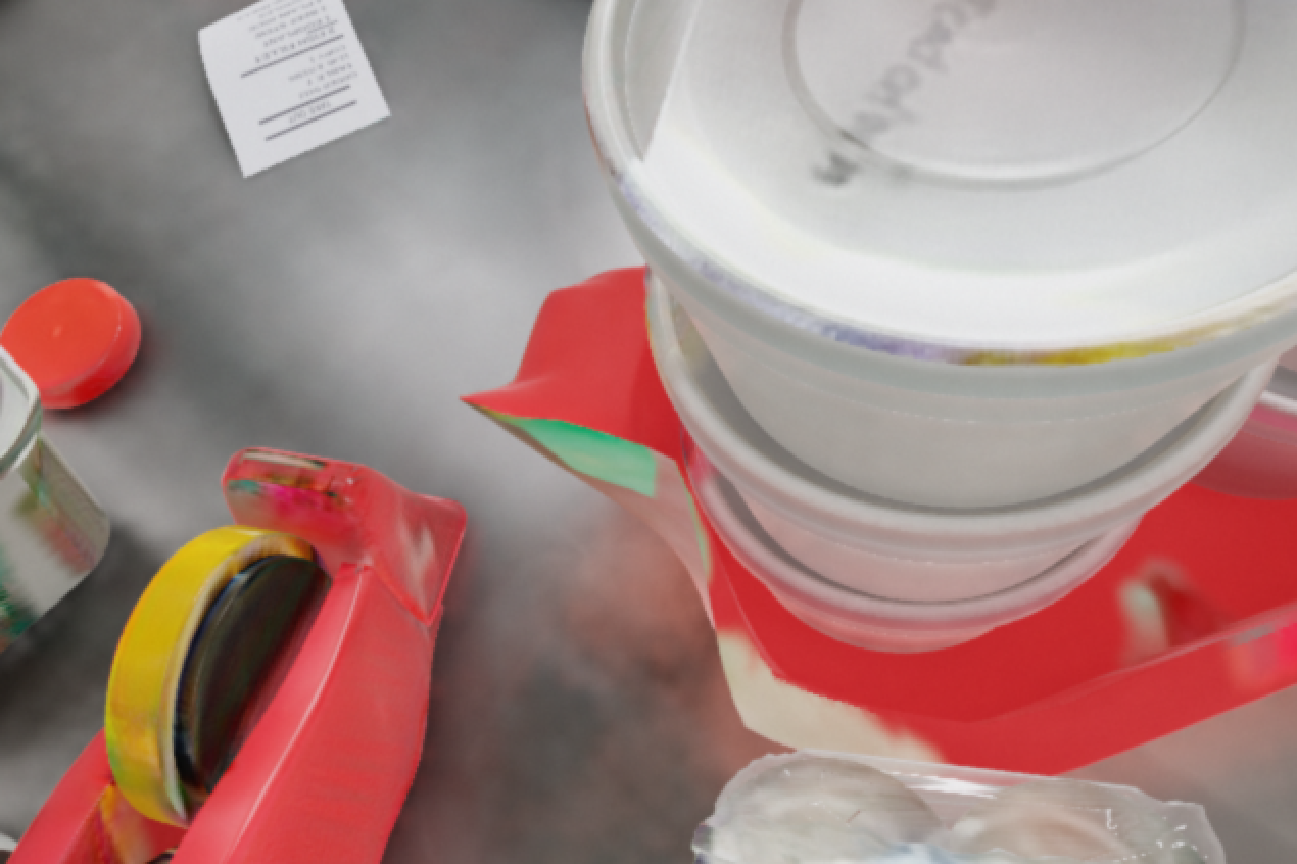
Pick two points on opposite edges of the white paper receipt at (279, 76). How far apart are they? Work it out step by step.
Physical size ≈ 7.9 cm
Opposite edges: (216, 103), (359, 42)
Size in the image = √((359 - 216)² + (103 - 42)²) = 155 px
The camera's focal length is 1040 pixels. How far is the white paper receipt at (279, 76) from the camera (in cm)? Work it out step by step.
Distance from the camera = focal length · physical size / size in the image = 1040 · 7.9 / 155 = 53.0 cm
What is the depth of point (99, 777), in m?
0.305
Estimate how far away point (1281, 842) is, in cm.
32.3
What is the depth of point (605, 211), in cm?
46.9
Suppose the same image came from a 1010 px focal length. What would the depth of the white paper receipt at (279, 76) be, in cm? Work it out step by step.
Distance from the camera = focal length · physical size / size in the image = 1010 · 7.9 / 155 = 51.5 cm
